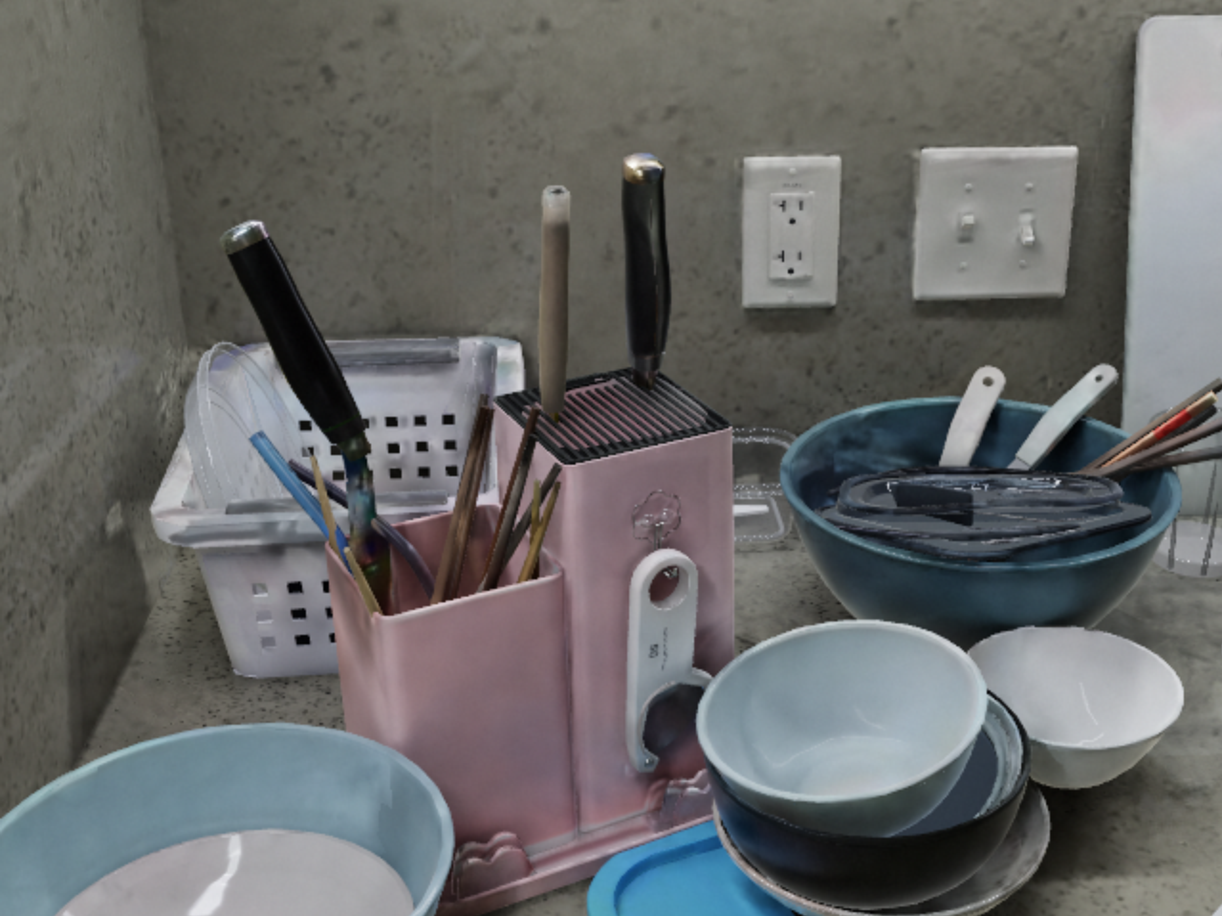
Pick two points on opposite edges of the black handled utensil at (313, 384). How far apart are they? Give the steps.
True span ~ 19.3 cm
Edges: (244, 222), (392, 566)
Span in the image = sqrt((392 - 244)**2 + (566 - 222)**2) = 374 px
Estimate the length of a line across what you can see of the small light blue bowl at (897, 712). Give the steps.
True span ~ 14.8 cm
Edges: (700, 700), (973, 746)
Span in the image = sqrt((973 - 700)**2 + (746 - 700)**2) = 277 px
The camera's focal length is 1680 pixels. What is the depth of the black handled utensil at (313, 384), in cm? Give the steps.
Distance from the camera = focal length * true span / span in the image = 1680 * 19.3 / 374 = 86.7 cm
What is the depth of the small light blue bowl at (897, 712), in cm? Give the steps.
Distance from the camera = focal length * true span / span in the image = 1680 * 14.8 / 277 = 89.8 cm
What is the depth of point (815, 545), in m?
1.044
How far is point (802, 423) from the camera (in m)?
1.306
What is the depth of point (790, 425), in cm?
130.6
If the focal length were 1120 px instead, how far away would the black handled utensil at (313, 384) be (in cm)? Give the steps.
Distance from the camera = focal length * true span / span in the image = 1120 * 19.3 / 374 = 57.8 cm
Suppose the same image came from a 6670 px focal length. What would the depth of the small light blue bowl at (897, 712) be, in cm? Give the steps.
Distance from the camera = focal length * true span / span in the image = 6670 * 14.8 / 277 = 356.4 cm
